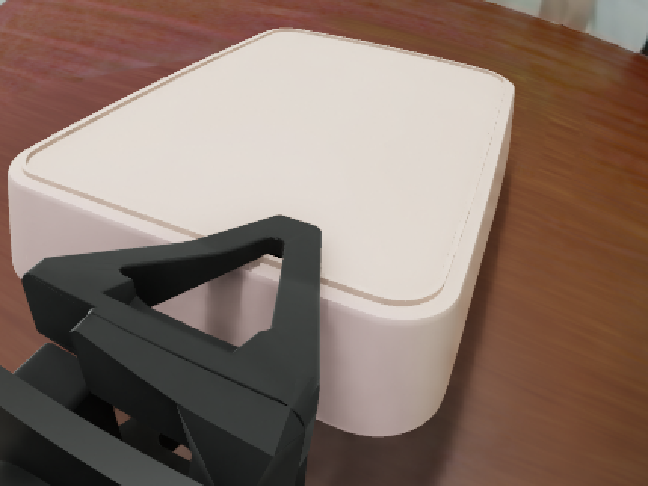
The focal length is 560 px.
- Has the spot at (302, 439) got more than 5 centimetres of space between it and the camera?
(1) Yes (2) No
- (1)
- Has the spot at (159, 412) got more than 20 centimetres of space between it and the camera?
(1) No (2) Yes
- (1)
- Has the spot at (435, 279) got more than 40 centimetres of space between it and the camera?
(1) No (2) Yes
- (1)
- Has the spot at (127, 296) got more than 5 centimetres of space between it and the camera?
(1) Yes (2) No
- (1)
